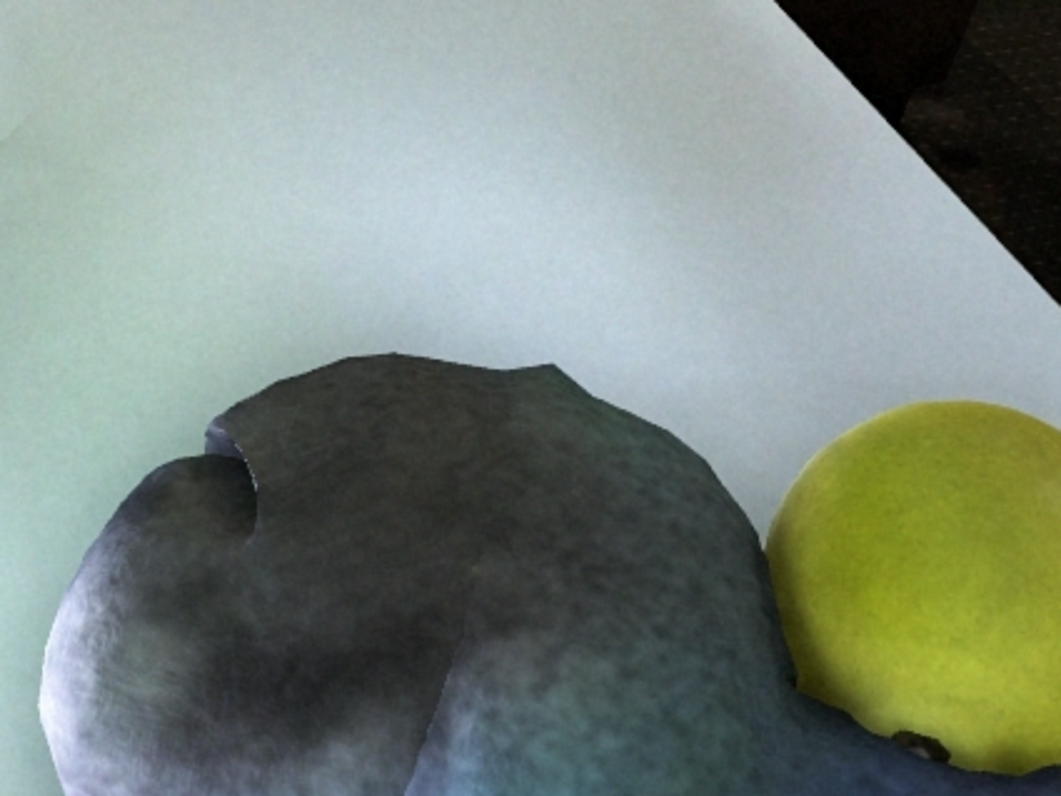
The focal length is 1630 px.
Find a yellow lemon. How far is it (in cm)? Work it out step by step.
Pixel: (949, 520)
Endpoints: (949, 402), (949, 762)
Size in the image = 762 - 402 = 360 px
Physical size ≈ 6.2 cm
Depth = focal length × physical size / size in the image = 1630 × 6.2 / 360 = 28.1 cm
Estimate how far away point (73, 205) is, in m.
0.411
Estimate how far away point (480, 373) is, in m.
0.320
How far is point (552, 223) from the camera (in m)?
0.421
